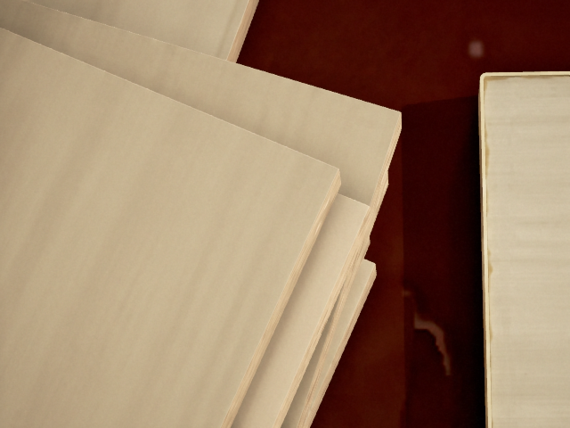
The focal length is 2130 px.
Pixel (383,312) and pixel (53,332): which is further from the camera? pixel (383,312)
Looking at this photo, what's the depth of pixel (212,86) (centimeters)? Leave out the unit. 65.6
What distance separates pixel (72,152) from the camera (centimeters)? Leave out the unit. 61.8
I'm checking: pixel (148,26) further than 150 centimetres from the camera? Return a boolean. false
